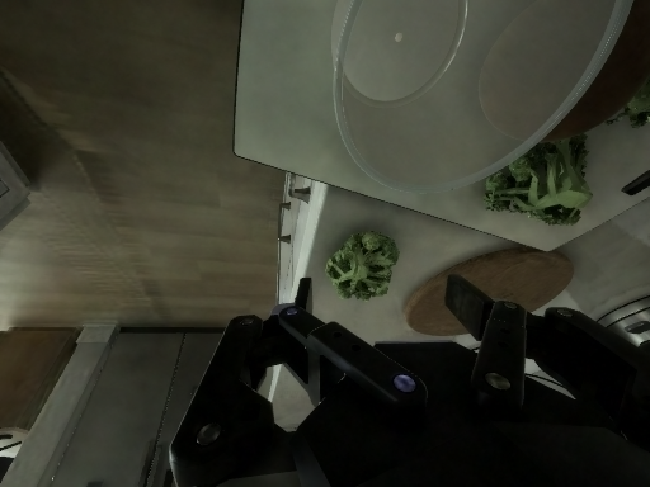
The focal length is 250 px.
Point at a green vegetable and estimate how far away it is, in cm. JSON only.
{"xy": [378, 254], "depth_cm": 19.3}
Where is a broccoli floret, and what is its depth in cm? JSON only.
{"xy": [531, 195], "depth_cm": 15.4}
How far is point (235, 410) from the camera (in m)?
0.07
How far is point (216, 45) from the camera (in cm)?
84.5
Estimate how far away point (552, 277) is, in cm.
27.5
